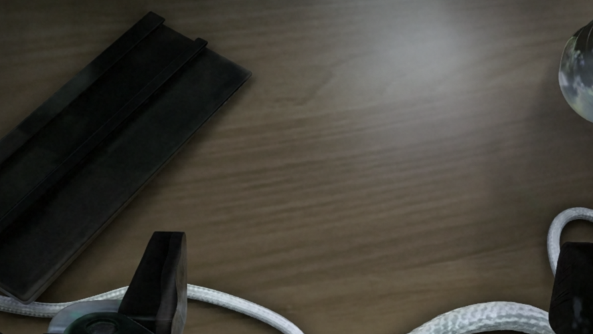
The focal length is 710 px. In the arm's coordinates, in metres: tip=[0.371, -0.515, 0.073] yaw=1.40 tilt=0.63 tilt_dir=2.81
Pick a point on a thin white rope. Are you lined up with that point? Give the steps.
Thin white rope: at (278, 324)
Where the gripper would land if it went straight down: (257, 305)
Offset right in the image ≈ 0.010 m
Offset up in the image ≈ -0.008 m
Image right, in the arm's axes = (cos(yaw), sin(yaw)) = (cos(1.40), sin(1.40)) = (0.170, 0.985)
Image up, in the arm's axes = (-sin(yaw), cos(yaw)) = (-0.985, 0.170)
Move = offset right × image right + offset up × image up = 0.010 × (0.170, 0.985) + (-0.008) × (-0.985, 0.170) = (0.010, 0.008) m
New position = tip + move = (0.371, -0.515) + (0.010, 0.008) = (0.381, -0.507) m
Length of the move = √(0.010² + 0.008²) = 0.013 m
Lined up (within 0.02 m)? 0.013 < 0.02, so yes
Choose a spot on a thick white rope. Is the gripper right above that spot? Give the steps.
Thick white rope: at (529, 318)
Where the gripper would land if it went straight down: (257, 305)
Offset right in the image ≈ 0.134 m
Offset up in the image ≈ -0.004 m
Image right, in the arm's axes = (cos(yaw), sin(yaw)) = (cos(1.40), sin(1.40)) = (0.170, 0.985)
Image up, in the arm's axes = (-sin(yaw), cos(yaw)) = (-0.985, 0.170)
Move = offset right × image right + offset up × image up = 0.134 × (0.170, 0.985) + (-0.004) × (-0.985, 0.170) = (0.027, 0.131) m
New position = tip + move = (0.371, -0.515) + (0.027, 0.131) = (0.398, -0.384) m
Length of the move = √(0.027² + 0.131²) = 0.134 m
Lined up (within 0.02 m)? 0.134 ≥ 0.02, so no
